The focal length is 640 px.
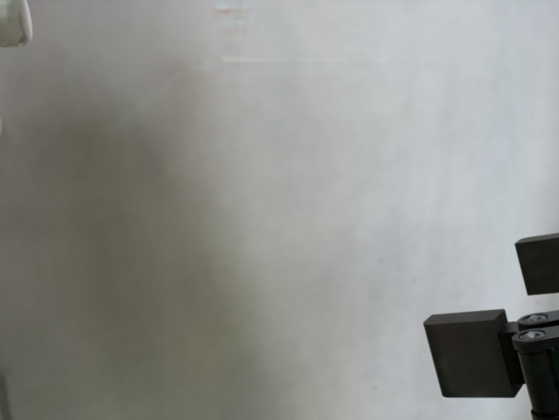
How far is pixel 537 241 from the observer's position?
0.212 meters

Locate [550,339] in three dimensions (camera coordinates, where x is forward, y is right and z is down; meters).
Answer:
(0.125, 0.052, 0.025)

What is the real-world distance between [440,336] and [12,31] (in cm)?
12.6

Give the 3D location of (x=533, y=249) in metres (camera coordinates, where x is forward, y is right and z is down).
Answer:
(0.213, 0.083, 0.013)

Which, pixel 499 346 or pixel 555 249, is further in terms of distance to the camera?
pixel 555 249

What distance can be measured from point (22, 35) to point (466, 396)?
13.8 centimetres

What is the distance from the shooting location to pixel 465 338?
0.148 m

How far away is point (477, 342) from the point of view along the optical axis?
146mm

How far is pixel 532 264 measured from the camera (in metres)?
0.215

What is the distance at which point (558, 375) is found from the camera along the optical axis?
128mm

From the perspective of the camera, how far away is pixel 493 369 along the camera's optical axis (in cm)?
14.5

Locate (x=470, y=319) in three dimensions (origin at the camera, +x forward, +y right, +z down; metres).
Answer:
(0.148, 0.044, 0.025)

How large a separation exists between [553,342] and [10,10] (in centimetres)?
14.2

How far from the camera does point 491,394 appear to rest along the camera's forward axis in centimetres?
14.7

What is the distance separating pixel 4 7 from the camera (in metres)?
0.154

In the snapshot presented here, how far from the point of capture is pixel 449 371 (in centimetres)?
15.2

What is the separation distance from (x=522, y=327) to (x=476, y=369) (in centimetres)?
1.8

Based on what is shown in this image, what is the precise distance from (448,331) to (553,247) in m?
0.079
